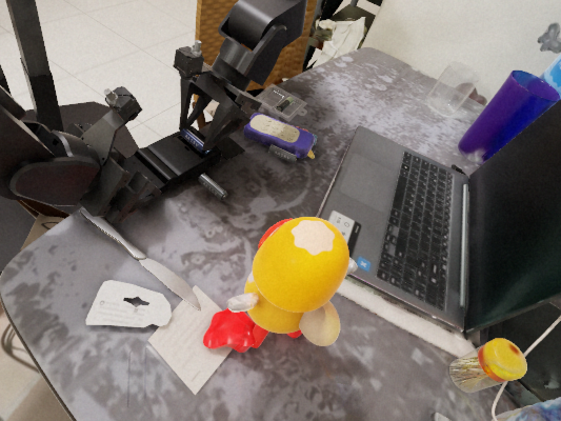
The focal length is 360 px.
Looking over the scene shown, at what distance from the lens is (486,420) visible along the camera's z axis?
1.450 ft

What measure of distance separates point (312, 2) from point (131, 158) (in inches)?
34.15

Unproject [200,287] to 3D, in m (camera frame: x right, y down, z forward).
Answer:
(-0.098, 0.094, 0.441)

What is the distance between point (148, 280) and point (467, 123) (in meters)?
0.838

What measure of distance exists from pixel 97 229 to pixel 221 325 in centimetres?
20.0

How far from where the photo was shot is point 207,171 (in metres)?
0.565

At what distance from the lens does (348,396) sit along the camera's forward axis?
0.412m

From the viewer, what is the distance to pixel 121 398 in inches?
13.64

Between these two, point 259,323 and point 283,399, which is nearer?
point 259,323

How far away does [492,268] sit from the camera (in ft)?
1.702

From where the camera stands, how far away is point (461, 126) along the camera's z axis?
89.2 centimetres

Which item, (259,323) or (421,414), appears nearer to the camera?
(259,323)

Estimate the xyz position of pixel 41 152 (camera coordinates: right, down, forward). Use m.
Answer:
(-0.218, -0.053, 0.324)

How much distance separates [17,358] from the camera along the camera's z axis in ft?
1.779

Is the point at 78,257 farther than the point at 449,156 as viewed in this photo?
No

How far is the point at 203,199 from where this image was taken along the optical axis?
20.76 inches

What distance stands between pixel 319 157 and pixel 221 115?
9.22 inches
